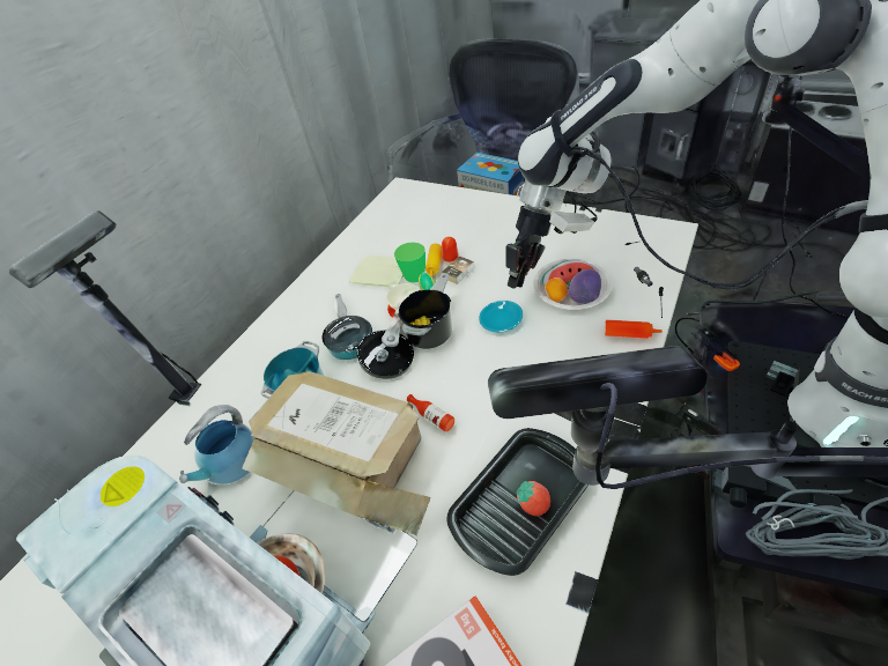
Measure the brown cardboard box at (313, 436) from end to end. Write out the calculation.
Physical size ≈ 28.5 cm
Endpoints: (252, 416), (406, 467)
Apparent size = √((406 − 252)² + (467 − 416)²) = 162 px
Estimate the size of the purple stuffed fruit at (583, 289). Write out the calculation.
Physical size ≈ 7.4 cm
Endpoints: (583, 270), (583, 304)
Apparent size = 304 − 270 = 34 px
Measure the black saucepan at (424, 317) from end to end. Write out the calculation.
Physical size ≈ 13.5 cm
Endpoints: (422, 290), (428, 348)
Apparent size = √((428 − 422)² + (348 − 290)²) = 58 px
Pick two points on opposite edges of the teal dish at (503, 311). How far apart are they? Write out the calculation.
Physical size ≈ 9.9 cm
Endpoints: (478, 316), (522, 316)
Apparent size = 522 − 478 = 44 px
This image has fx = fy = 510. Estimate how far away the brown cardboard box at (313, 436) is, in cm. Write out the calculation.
Distance = focal length × physical size ÷ apparent size = 510 × 28.5 ÷ 162 = 89.7 cm
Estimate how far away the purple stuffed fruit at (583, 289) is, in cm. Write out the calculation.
Distance = focal length × physical size ÷ apparent size = 510 × 7.4 ÷ 34 = 111.0 cm
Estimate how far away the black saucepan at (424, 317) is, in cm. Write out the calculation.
Distance = focal length × physical size ÷ apparent size = 510 × 13.5 ÷ 58 = 118.7 cm
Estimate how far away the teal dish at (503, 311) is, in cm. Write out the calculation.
Distance = focal length × physical size ÷ apparent size = 510 × 9.9 ÷ 44 = 114.8 cm
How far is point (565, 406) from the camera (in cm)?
41.4
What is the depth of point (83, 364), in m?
1.159
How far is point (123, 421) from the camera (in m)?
1.275
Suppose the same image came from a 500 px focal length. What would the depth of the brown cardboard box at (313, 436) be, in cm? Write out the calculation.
Distance = focal length × physical size ÷ apparent size = 500 × 28.5 ÷ 162 = 88.0 cm
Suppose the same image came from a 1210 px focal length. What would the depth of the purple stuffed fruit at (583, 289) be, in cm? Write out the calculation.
Distance = focal length × physical size ÷ apparent size = 1210 × 7.4 ÷ 34 = 263.4 cm
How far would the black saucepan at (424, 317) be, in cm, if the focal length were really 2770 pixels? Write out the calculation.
Distance = focal length × physical size ÷ apparent size = 2770 × 13.5 ÷ 58 = 644.7 cm
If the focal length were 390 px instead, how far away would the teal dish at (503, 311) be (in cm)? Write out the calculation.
Distance = focal length × physical size ÷ apparent size = 390 × 9.9 ÷ 44 = 87.8 cm
